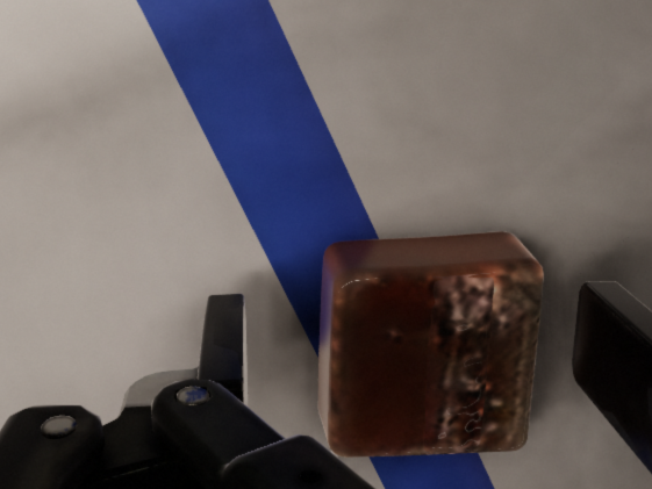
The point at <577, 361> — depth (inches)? 6.8 inches
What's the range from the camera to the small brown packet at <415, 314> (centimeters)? 17.1 centimeters
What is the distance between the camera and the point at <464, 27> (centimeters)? 16.9 centimeters
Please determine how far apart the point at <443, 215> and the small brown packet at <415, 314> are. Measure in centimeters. 2.4 centimeters
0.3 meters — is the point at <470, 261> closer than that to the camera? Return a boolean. True
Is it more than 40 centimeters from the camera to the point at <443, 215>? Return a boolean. False
